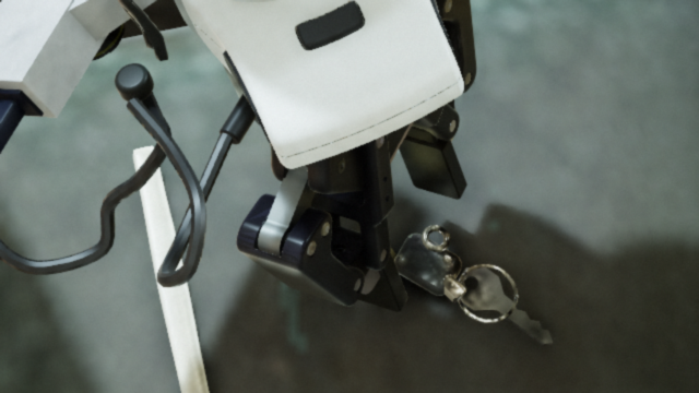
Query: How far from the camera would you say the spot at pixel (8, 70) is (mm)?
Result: 853
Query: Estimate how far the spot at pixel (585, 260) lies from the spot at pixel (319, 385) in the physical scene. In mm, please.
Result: 127
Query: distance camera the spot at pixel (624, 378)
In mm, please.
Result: 1017
